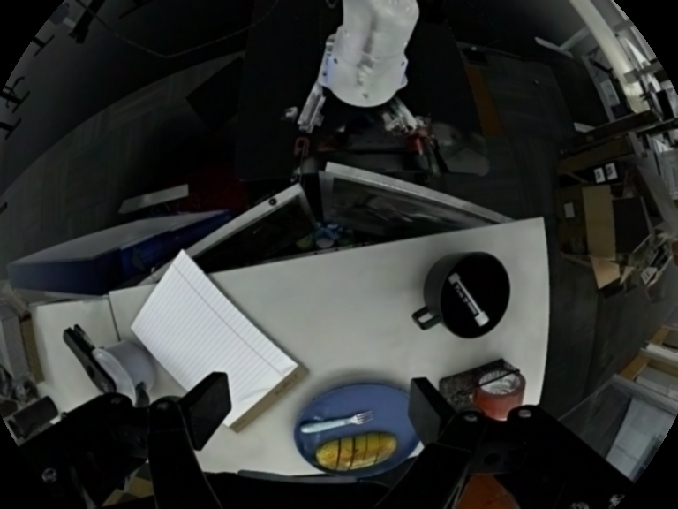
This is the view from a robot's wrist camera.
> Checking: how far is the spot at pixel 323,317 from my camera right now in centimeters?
40.3
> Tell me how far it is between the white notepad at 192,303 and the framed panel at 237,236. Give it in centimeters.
24.1
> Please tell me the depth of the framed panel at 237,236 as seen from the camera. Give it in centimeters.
59.0
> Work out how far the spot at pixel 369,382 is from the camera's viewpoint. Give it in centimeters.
39.9
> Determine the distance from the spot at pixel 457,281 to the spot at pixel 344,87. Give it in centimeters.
39.7
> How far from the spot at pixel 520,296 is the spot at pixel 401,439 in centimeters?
37.1
